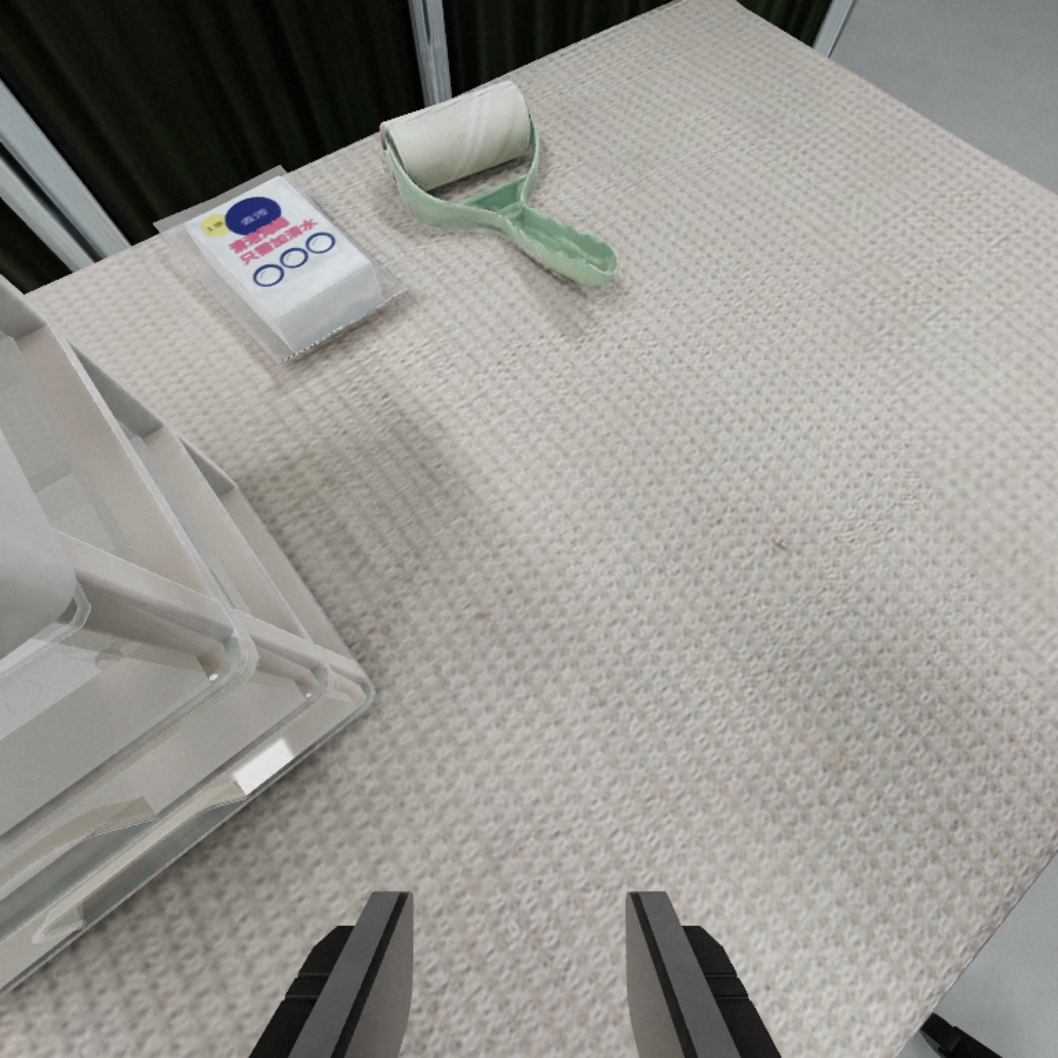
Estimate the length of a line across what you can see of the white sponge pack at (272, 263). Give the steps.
Real size ≈ 8.7 cm
Endpoints: (226, 308), (324, 214)
Size in the image = sqrt((324 - 226)^2 + (308 - 214)^2) = 136 px
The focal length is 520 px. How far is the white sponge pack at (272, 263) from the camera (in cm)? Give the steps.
Depth = focal length * real size / size in the image = 520 * 8.7 / 136 = 33.3 cm
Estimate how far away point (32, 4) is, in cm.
44.9
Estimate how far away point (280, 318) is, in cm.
30.5
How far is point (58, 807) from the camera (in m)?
0.12
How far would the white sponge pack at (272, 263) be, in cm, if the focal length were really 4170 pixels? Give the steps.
Depth = focal length * real size / size in the image = 4170 * 8.7 / 136 = 266.8 cm
